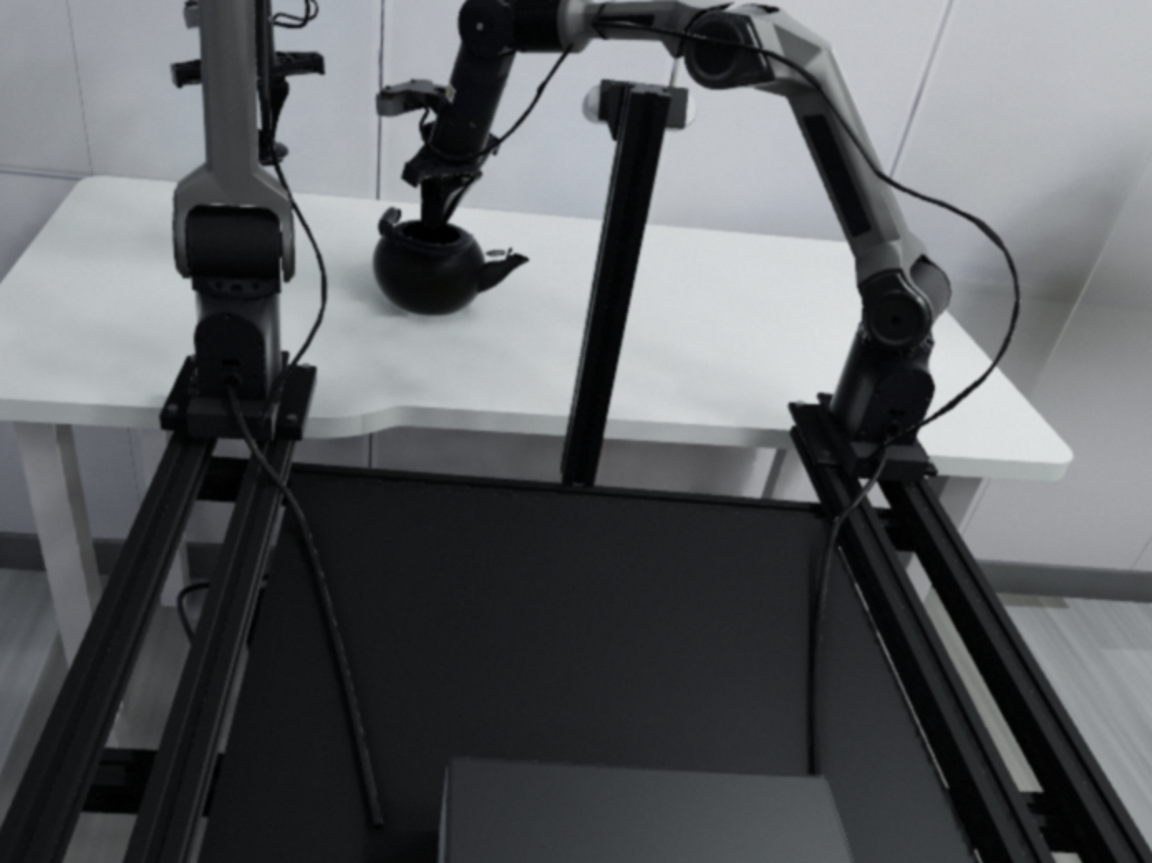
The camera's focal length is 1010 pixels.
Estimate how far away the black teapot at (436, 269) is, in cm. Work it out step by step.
Actual size ≈ 14.8 cm
Endpoints: (373, 251), (495, 286)
Size in the image = √((495 − 373)² + (286 − 251)²) = 127 px
Distance from the camera = focal length × actual size / size in the image = 1010 × 14.8 / 127 = 117.7 cm
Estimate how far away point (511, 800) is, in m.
0.570
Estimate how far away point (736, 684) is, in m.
0.763
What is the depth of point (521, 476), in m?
1.811
